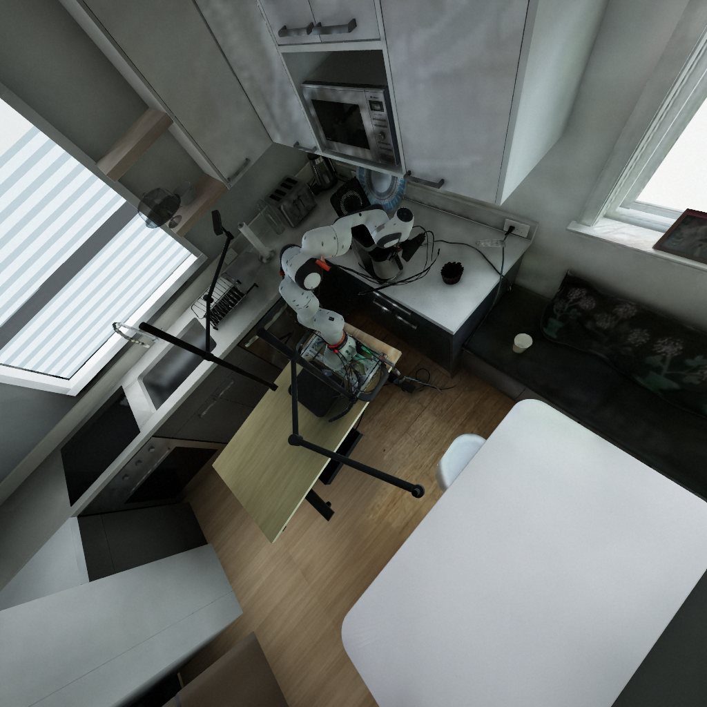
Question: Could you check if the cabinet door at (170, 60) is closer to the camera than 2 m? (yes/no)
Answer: yes

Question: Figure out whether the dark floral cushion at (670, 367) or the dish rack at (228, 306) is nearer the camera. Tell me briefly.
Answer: The dark floral cushion, I think.

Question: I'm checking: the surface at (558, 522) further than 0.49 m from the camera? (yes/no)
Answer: yes

